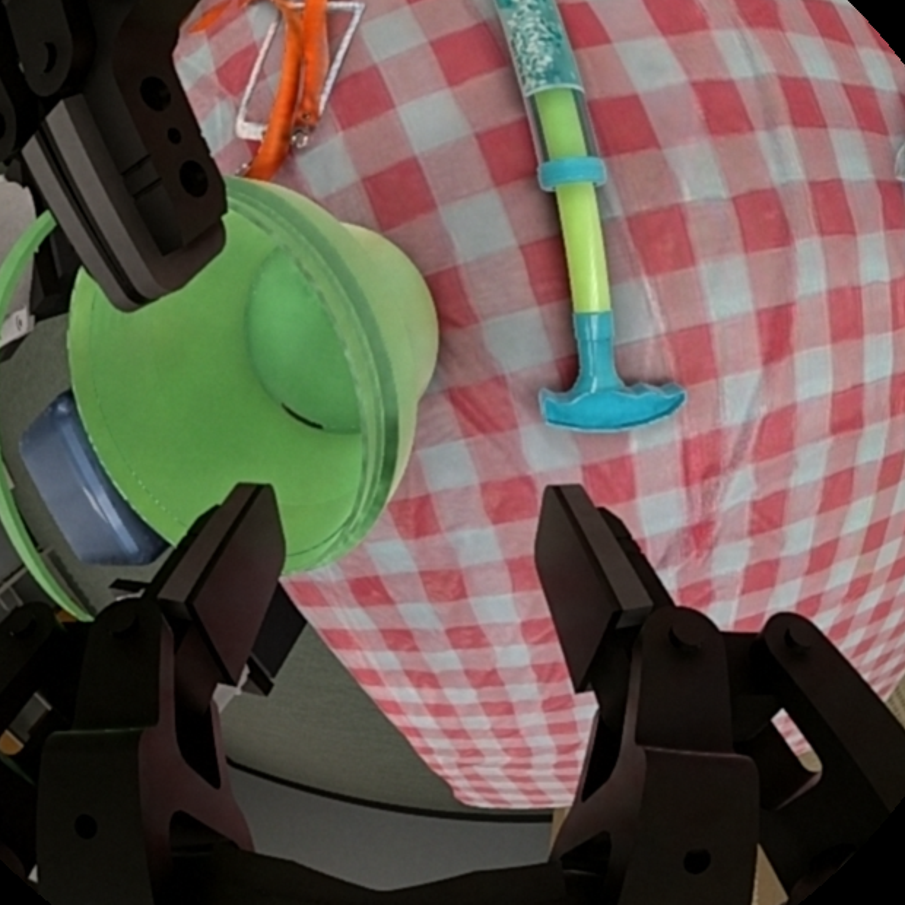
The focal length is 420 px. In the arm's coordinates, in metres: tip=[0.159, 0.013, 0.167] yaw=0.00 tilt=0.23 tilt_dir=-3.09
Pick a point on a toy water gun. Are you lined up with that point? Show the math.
Toy water gun: pixel (556, 75)
Going straight down, the gripper lands at: (481, 358)
Error right in the picture ~ 0.032 m
Error up in the picture ~ 0.138 m
Picture right, in the arm's axes = (cos(yaw), sin(yaw)) = (cos(0.00), sin(0.00)) = (1.000, 0.000)
Picture up, in the arm's axes = (-sin(yaw), cos(yaw)) = (0.000, 1.000)
Move = error right * picture right + error up * picture up = 0.032 * (1.000, 0.000) + 0.138 * (0.000, 1.000) = (0.032, 0.138) m
Target = tip + move = (0.159, 0.013) + (0.032, 0.138) = (0.191, 0.151) m
Distance to move = sqrt(0.032**2 + 0.138**2) = 0.142 m
Lined up (within 0.02 m)? 0.142 >= 0.02, so no
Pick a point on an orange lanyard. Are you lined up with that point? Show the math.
Orange lanyard: pixel (298, 97)
Going straight down, the gripper lands at: (481, 358)
Error right in the picture ~ -0.102 m
Error up in the picture ~ 0.151 m
Picture right, in the arm's axes = (cos(yaw), sin(yaw)) = (cos(0.00), sin(0.00)) = (1.000, 0.000)
Picture up, in the arm's axes = (-sin(yaw), cos(yaw)) = (0.000, 1.000)
Move = error right * picture right + error up * picture up = -0.102 * (1.000, 0.000) + 0.151 * (0.000, 1.000) = (-0.102, 0.151) m
Target = tip + move = (0.159, 0.013) + (-0.102, 0.151) = (0.057, 0.164) m
Distance to move = sqrt((-0.102)**2 + 0.151**2) = 0.182 m
Lined up (within 0.02 m)? 0.182 >= 0.02, so no
